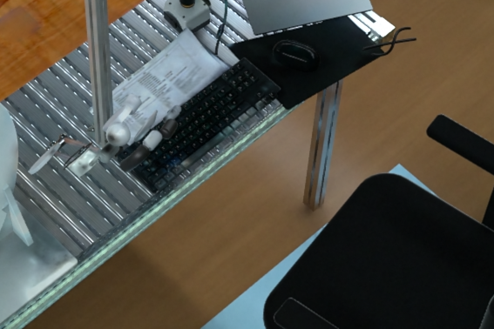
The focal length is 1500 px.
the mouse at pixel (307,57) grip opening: 0.06m
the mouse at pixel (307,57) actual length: 0.10m
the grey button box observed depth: 3.22m
